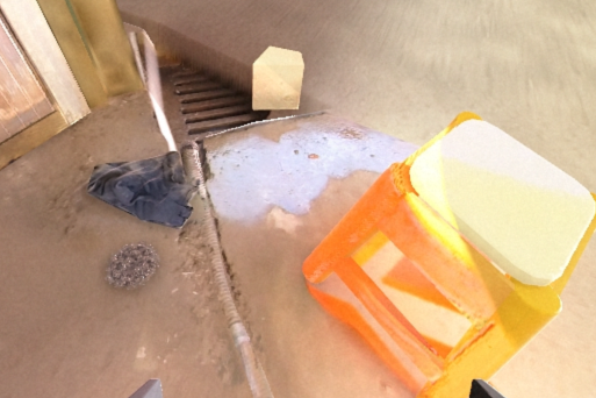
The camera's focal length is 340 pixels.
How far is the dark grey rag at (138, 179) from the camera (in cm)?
65.4
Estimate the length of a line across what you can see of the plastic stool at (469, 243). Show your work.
True size: about 29.2 cm
Edges: (382, 327), (552, 165)
Apparent size = sqrt((552 - 382)^2 + (327 - 165)^2) = 235 px
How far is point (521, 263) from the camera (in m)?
0.31
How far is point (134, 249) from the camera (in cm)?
54.9
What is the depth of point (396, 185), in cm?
37.1
